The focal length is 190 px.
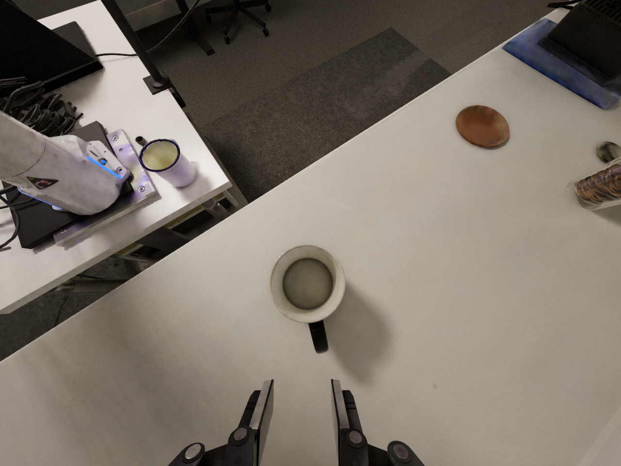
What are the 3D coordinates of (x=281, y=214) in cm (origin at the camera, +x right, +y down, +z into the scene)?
(-5.2, -3.4, 34.2)

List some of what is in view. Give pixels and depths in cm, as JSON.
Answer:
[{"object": "clear container", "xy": [606, 187], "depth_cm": 30.3}, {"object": "cup", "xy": [312, 288], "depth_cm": 29.4}, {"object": "brown disc", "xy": [489, 130], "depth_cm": 38.9}, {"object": "white mug", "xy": [162, 158], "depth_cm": 50.0}, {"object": "flat blue rectangle", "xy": [531, 54], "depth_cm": 45.3}]

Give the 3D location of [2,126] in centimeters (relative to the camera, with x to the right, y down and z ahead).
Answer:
(-50.6, -17.5, 31.1)

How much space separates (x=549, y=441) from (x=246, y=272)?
48.1 cm

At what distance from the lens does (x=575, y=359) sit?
28.1 cm

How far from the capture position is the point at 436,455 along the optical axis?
24.9 centimetres

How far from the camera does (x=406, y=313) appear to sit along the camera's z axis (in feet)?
0.97

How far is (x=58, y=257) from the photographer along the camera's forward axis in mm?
463

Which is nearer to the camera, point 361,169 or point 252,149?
point 361,169

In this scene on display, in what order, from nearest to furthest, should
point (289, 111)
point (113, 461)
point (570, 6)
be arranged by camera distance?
point (113, 461) → point (570, 6) → point (289, 111)

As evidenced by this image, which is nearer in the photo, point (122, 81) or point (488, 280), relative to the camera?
point (488, 280)

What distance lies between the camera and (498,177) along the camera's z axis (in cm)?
36.6

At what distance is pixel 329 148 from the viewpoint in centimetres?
145.3

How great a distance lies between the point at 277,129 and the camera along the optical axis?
149.9cm

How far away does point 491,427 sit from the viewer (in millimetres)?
257

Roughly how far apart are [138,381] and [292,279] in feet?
0.84

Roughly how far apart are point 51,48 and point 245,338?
0.99 m

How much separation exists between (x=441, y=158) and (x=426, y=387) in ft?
1.30
